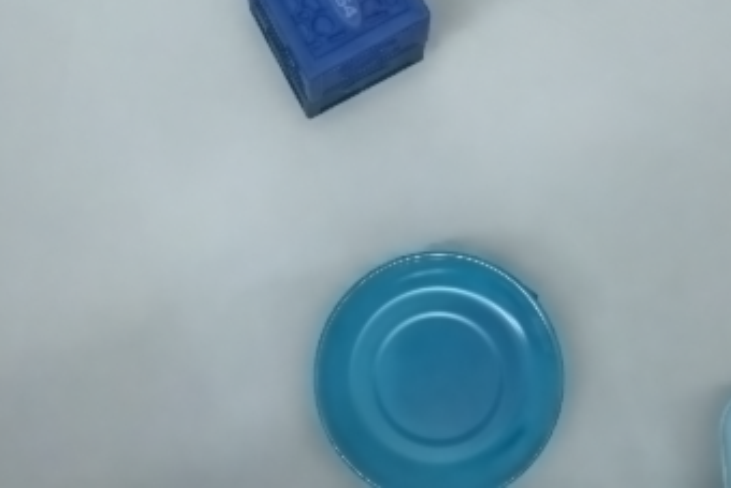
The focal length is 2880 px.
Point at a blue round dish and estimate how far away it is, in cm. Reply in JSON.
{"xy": [439, 396], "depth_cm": 112.6}
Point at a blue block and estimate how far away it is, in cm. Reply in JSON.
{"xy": [347, 3], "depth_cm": 109.3}
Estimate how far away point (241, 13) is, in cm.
120.1
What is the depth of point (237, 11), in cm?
120.1
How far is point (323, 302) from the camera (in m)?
1.177
